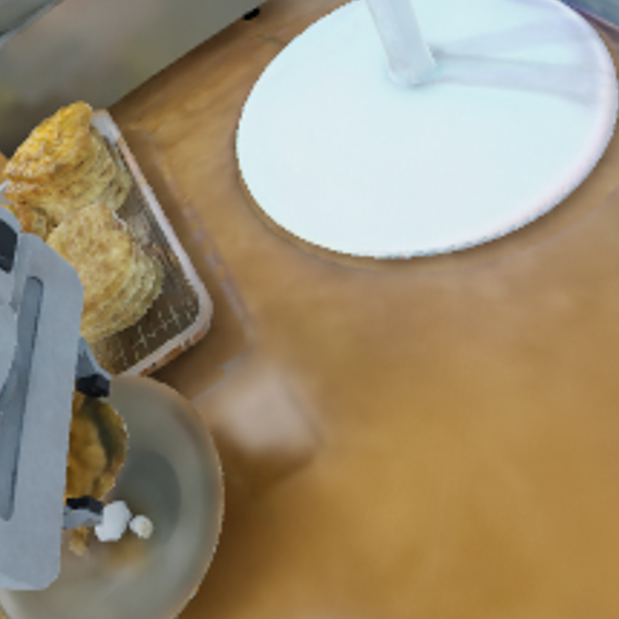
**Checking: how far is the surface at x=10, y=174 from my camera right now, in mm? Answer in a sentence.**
The estimated depth of the surface at x=10, y=174 from the camera is 578 millimeters.

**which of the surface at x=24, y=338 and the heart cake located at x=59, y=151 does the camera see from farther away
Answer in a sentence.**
Of the pair the surface at x=24, y=338 and the heart cake located at x=59, y=151, the one farther out is the heart cake located at x=59, y=151.

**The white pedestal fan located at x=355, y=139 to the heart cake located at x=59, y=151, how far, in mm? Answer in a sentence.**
The vector from the white pedestal fan located at x=355, y=139 to the heart cake located at x=59, y=151 has a length of 309 millimeters.

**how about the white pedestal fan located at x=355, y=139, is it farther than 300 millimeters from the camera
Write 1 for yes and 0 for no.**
1

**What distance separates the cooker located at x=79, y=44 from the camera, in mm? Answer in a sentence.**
The camera is separated from the cooker located at x=79, y=44 by 642 millimeters.

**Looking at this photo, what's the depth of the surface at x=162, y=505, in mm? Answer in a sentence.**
Along the camera's viewing axis, the surface at x=162, y=505 is 420 millimeters out.

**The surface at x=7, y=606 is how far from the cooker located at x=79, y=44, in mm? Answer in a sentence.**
The actual distance between the cooker located at x=79, y=44 and the surface at x=7, y=606 is close to 635 millimeters.

